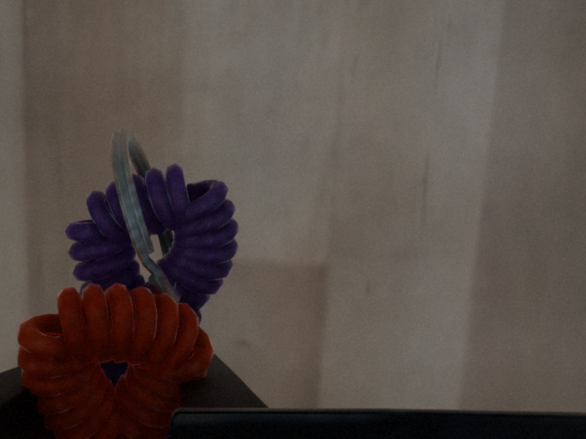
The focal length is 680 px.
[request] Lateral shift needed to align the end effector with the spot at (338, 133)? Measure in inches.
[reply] 1.6 in right.
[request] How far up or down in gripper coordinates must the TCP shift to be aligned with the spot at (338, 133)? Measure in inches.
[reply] 1.3 in up.
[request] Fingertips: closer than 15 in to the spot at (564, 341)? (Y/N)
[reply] Y.
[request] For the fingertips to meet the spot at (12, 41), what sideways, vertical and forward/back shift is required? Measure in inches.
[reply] 2.1 in left; 2.4 in up; 3.9 in forward.
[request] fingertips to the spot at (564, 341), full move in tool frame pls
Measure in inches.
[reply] 4.6 in right; 1.3 in down; 4.2 in forward.
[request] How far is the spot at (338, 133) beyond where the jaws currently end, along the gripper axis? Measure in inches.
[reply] Approximately 4.0 in.
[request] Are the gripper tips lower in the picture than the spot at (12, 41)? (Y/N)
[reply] Y.
